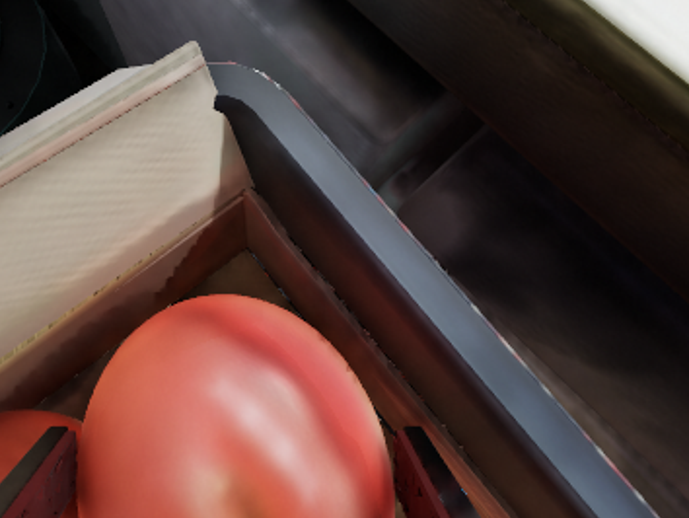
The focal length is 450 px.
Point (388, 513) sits 0.13 metres from the camera.
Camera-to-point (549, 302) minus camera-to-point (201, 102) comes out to 0.31 metres.
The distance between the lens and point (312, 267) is 0.15 metres.
